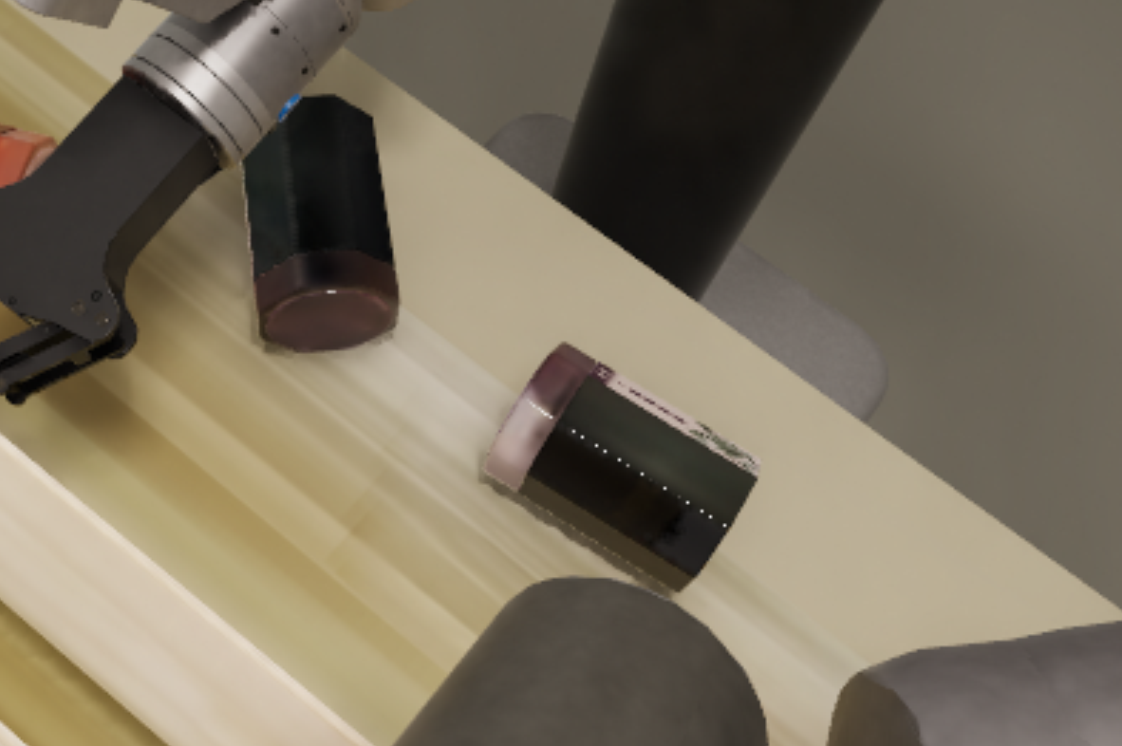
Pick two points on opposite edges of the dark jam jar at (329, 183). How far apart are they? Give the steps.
True size ≈ 6.9 cm
Endpoints: (245, 192), (381, 178)
Apparent size = √((381 - 245)² + (192 - 178)²) = 137 px
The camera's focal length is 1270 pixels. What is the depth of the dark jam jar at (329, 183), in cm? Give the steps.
Distance = focal length × true size / apparent size = 1270 × 6.9 / 137 = 64.0 cm
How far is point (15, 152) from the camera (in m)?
0.612
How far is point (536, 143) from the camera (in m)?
1.320
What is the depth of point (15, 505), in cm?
43.8
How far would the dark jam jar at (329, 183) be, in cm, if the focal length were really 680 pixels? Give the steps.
Distance = focal length × true size / apparent size = 680 × 6.9 / 137 = 34.2 cm
